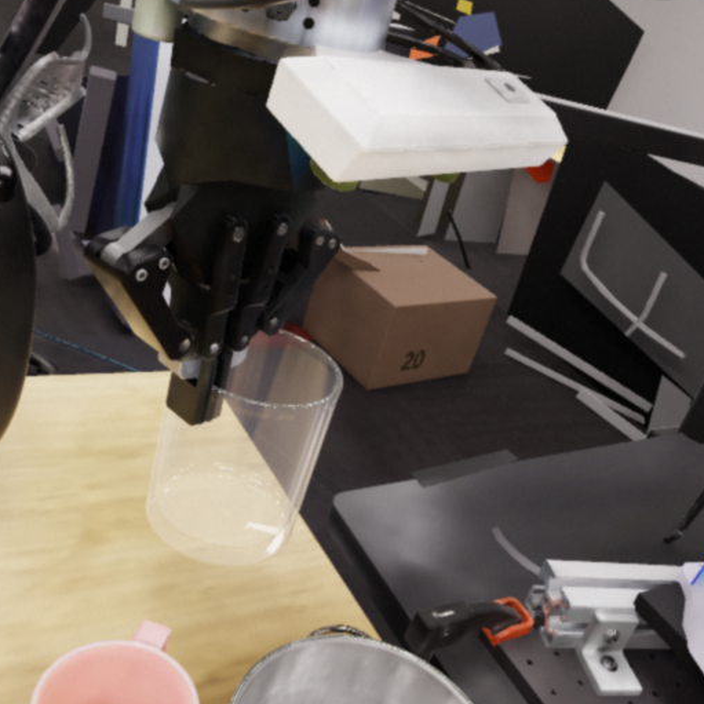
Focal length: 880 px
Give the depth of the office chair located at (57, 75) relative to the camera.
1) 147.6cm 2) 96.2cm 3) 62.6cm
1
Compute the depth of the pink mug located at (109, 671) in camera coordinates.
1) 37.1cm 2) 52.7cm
1
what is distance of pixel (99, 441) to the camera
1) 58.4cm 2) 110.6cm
1
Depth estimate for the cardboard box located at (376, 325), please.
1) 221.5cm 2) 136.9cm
1
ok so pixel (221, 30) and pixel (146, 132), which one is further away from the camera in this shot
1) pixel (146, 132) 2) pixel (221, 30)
1
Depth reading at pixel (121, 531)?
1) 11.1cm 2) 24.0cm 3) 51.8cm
3
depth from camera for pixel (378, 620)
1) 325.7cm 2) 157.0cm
2
